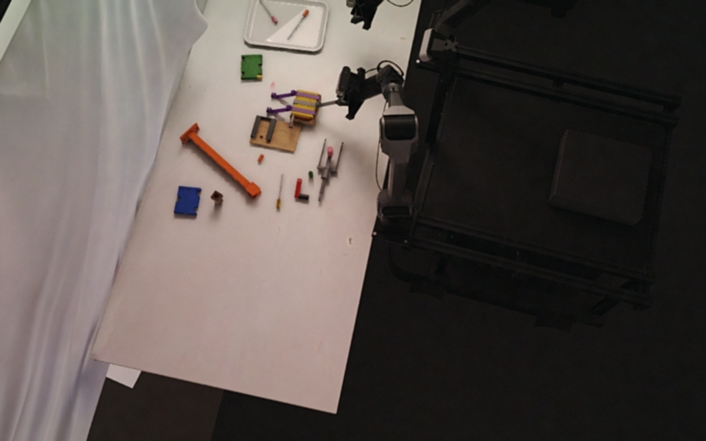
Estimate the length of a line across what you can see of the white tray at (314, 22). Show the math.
Physical span ~ 26.1 cm
Opposite edges: (247, 17), (326, 27)
Span in the image = sqrt((326 - 247)**2 + (27 - 17)**2) = 80 px
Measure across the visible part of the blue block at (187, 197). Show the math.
Physical span ~ 8.7 cm
Opposite edges: (185, 214), (190, 186)
Span in the image = sqrt((190 - 185)**2 + (214 - 186)**2) = 28 px
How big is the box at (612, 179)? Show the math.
Physical span ~ 26.9 cm
Opposite edges: (555, 166), (646, 188)
Span in the image = sqrt((646 - 555)**2 + (188 - 166)**2) = 94 px
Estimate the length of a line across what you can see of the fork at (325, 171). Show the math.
Physical span ~ 16.7 cm
Opposite edges: (320, 201), (331, 146)
Span in the image = sqrt((331 - 320)**2 + (201 - 146)**2) = 56 px
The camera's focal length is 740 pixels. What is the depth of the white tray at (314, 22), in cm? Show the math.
Depth = focal length * physical span / span in the image = 740 * 26.1 / 80 = 241.4 cm
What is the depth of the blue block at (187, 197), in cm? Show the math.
Depth = focal length * physical span / span in the image = 740 * 8.7 / 28 = 229.9 cm
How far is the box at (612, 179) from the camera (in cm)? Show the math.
Depth = focal length * physical span / span in the image = 740 * 26.9 / 94 = 211.8 cm
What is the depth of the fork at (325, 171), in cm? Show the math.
Depth = focal length * physical span / span in the image = 740 * 16.7 / 56 = 220.7 cm
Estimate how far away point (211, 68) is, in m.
2.389
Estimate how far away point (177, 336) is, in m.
2.098
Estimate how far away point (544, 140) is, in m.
2.313
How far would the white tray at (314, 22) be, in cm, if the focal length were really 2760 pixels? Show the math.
Depth = focal length * physical span / span in the image = 2760 * 26.1 / 80 = 900.5 cm
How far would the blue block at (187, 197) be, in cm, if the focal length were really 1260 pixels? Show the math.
Depth = focal length * physical span / span in the image = 1260 * 8.7 / 28 = 391.5 cm
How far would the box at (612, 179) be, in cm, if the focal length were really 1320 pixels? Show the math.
Depth = focal length * physical span / span in the image = 1320 * 26.9 / 94 = 377.7 cm
